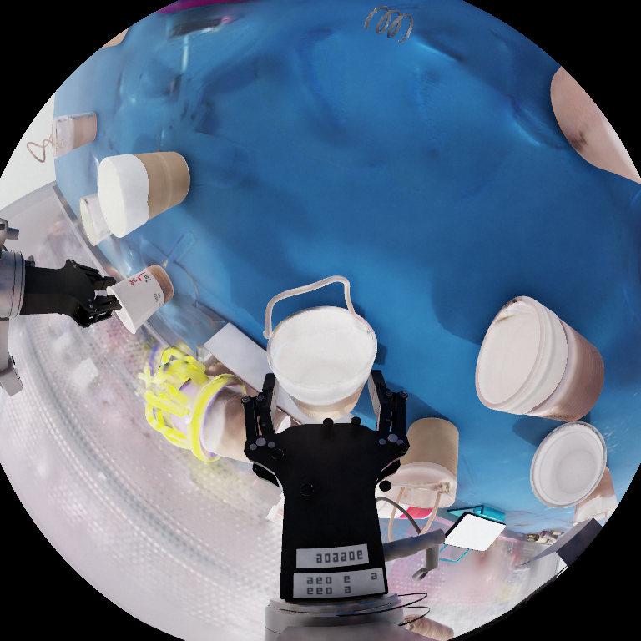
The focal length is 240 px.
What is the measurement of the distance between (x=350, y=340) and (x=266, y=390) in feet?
0.23

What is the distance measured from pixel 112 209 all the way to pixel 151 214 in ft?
0.17

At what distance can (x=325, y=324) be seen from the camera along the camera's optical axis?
18.1 cm

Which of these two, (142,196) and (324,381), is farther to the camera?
(324,381)

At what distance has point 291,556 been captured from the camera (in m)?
0.06

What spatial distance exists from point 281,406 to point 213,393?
6.6cm

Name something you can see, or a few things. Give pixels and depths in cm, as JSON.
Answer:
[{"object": "smartphone", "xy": [470, 535], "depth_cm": 25.0}, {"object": "white paper cup", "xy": [148, 294], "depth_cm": 23.6}, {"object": "tapered container", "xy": [522, 343], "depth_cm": 11.5}]

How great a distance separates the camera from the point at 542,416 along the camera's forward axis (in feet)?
0.27

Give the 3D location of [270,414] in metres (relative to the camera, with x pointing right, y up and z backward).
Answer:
(-0.031, -0.059, -0.141)

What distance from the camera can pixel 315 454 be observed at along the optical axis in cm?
11.2

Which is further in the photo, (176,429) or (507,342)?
(176,429)

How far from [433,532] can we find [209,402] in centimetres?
19.7

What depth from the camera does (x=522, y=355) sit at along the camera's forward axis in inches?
4.60

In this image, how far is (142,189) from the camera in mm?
120

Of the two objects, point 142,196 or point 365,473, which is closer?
point 365,473

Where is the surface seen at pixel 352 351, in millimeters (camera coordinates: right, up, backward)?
(25, -24, -184)

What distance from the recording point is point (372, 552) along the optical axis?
65mm

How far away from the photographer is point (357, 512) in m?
0.08
